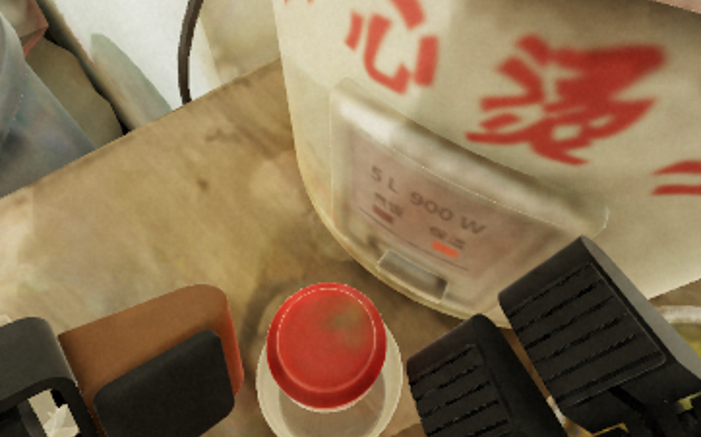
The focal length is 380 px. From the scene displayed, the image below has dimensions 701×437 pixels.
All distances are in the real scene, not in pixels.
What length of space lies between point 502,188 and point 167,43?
1.266 feet

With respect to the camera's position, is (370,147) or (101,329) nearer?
(101,329)

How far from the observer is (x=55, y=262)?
23.3cm

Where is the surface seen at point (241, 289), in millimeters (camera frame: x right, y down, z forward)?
(-63, 40, 228)

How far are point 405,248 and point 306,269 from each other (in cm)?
9.8

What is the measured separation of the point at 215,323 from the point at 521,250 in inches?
3.46

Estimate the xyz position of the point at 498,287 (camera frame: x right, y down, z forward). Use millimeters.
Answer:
(54, 25, 138)

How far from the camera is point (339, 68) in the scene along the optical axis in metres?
0.108

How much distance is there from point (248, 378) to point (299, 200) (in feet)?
0.363

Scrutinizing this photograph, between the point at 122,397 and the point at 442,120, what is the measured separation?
0.085 m

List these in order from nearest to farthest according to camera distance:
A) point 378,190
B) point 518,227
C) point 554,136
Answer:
point 554,136
point 518,227
point 378,190

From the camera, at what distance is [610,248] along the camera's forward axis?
10.8 centimetres

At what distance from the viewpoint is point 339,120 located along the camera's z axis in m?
0.116

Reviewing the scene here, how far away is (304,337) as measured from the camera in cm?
9.5

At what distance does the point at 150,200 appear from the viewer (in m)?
0.256

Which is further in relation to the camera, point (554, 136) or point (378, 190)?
point (378, 190)

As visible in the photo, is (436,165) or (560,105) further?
(436,165)

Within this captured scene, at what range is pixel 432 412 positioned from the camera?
0.293 feet

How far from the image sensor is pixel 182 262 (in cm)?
23.5

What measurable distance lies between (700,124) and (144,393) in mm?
109

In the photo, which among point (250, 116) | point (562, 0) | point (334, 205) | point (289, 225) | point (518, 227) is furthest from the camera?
point (250, 116)

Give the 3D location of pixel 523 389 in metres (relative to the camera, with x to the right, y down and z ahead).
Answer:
(0.038, 0.037, 0.085)

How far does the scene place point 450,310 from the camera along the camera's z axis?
0.628ft
